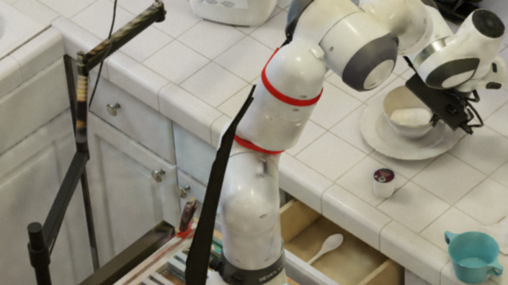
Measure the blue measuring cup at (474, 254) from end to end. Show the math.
Actual span ≈ 10.1 cm
Endpoints: (468, 231), (482, 282)
Span in pixels = sqrt((482 - 468)^2 + (282 - 231)^2) = 53 px
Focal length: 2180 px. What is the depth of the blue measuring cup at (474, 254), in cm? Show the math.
Distance from the camera = focal length * actual span / span in pixels = 2180 * 10.1 / 53 = 415.4 cm
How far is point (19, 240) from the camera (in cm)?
500.8
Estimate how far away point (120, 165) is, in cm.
493.3
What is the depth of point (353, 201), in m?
4.344
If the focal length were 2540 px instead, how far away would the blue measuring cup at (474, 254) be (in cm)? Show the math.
Distance from the camera = focal length * actual span / span in pixels = 2540 * 10.1 / 53 = 484.0 cm
